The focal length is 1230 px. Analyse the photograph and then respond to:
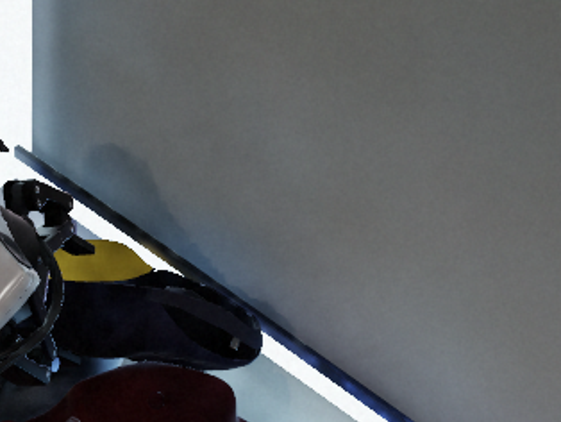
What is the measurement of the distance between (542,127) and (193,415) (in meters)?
0.34

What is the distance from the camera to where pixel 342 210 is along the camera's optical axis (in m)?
0.99

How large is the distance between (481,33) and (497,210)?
0.441 feet

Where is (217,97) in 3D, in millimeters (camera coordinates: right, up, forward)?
(-53, 94, 1025)

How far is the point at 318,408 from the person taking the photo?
110.5 cm

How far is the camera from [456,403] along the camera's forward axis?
1003 millimetres

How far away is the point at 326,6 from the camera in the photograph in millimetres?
894

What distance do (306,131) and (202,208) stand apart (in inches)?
6.93

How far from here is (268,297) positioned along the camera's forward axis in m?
1.10

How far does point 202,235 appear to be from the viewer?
3.702 feet

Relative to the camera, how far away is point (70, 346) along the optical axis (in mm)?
1021

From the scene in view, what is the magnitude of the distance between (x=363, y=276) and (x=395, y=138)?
0.475 feet

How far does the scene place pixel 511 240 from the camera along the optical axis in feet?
2.89

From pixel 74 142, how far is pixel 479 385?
0.47 meters

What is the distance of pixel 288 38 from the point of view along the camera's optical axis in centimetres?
93.6

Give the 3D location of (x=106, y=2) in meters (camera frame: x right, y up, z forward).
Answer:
(-0.151, 0.180, 1.065)

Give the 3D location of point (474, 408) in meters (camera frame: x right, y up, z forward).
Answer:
(0.156, -0.159, 0.991)
